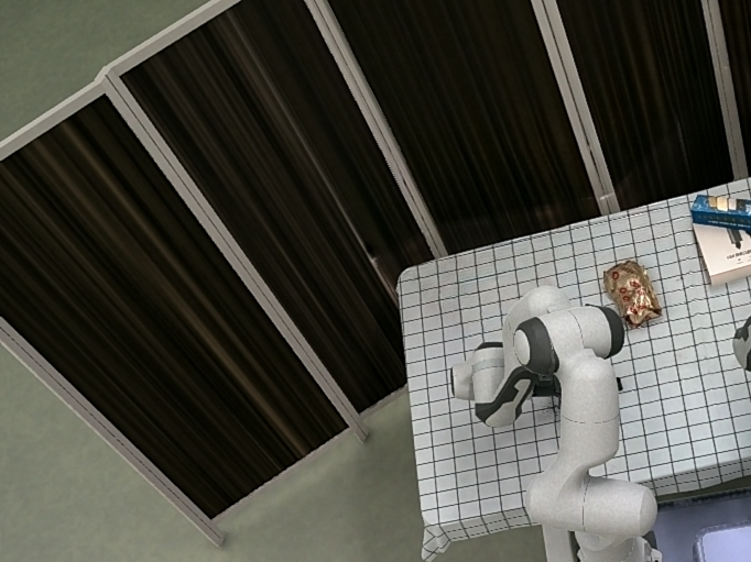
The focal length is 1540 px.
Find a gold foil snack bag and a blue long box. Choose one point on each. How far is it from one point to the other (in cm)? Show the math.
Gold foil snack bag: at (639, 302), depth ≈ 354.2 cm
Blue long box: at (733, 218), depth ≈ 353.0 cm
Gap in the image plane ≈ 28.9 cm
Depth gap = 354.2 - 353.0 = 1.2 cm
Straight-line distance = sqrt(gap in the image plane^2 + depth gap^2) = sqrt(28.9^2 + 1.2^2) = 28.9 cm
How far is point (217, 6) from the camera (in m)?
3.06
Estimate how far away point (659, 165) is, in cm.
397.1
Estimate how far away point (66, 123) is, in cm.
307.6
